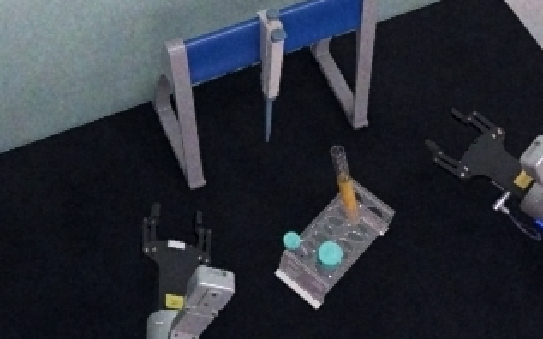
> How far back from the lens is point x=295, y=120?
Point x=295, y=120 sits 51.6 inches from the camera.
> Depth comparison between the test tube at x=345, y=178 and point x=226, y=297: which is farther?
Comparing point x=226, y=297 and the test tube at x=345, y=178, the more distant object is the test tube at x=345, y=178.
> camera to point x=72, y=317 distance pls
Looking through the camera, point x=72, y=317 is about 44.7 inches away.
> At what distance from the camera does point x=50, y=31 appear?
Along the camera's viewing axis, point x=50, y=31 is 41.6 inches out.
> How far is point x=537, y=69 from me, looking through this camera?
The depth at point x=537, y=69 is 54.8 inches.
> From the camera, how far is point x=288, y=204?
In this image, the depth of point x=288, y=204 is roughly 49.0 inches.
